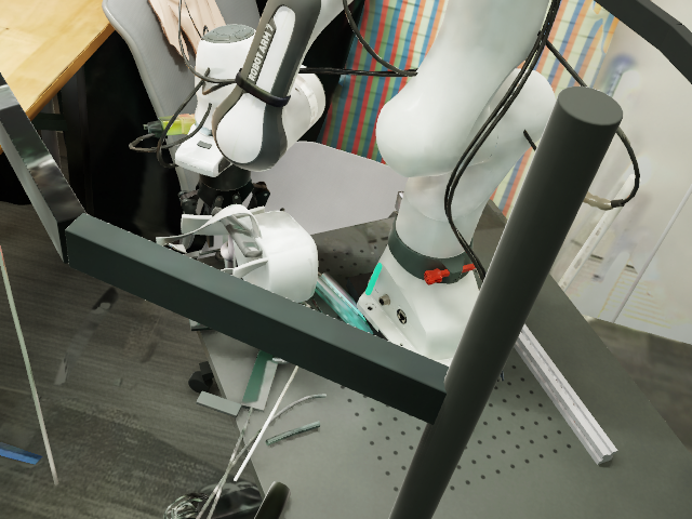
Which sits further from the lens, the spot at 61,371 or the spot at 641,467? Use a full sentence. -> Between the spot at 61,371 and the spot at 641,467, the one that lies farther from the camera is the spot at 61,371.
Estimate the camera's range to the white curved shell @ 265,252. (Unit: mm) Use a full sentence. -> The white curved shell @ 265,252 lies at roughly 1036 mm from the camera.
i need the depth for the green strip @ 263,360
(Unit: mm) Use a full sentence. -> The distance between the lens and the green strip @ 263,360 is 1184 mm.
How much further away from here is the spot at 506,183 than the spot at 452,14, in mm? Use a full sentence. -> The spot at 506,183 sits deeper in the scene than the spot at 452,14, by 1152 mm.
